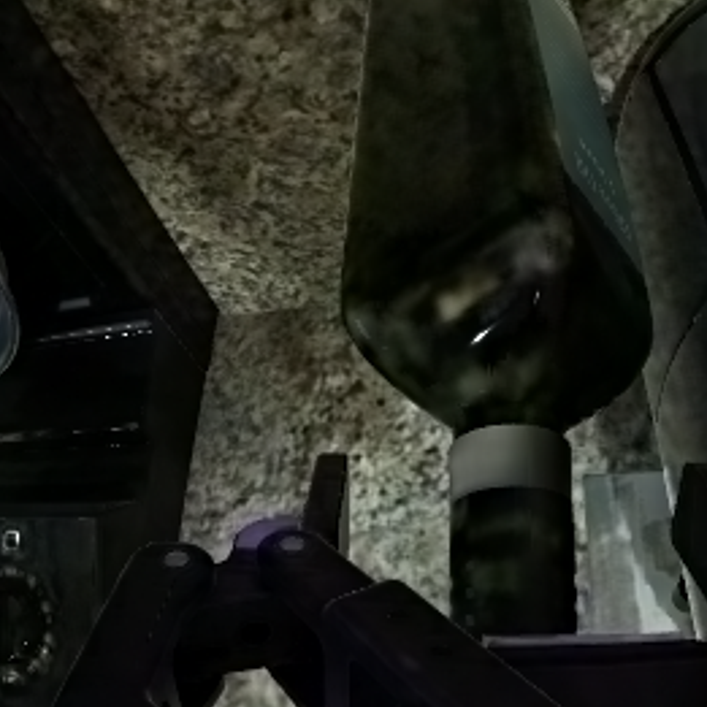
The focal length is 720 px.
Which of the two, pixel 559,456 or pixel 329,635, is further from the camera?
Pixel 559,456.
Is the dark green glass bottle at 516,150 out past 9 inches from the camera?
No.
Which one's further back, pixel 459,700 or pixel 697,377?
Pixel 697,377.
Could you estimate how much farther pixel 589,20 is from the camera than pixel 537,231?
Roughly 6.6 inches.
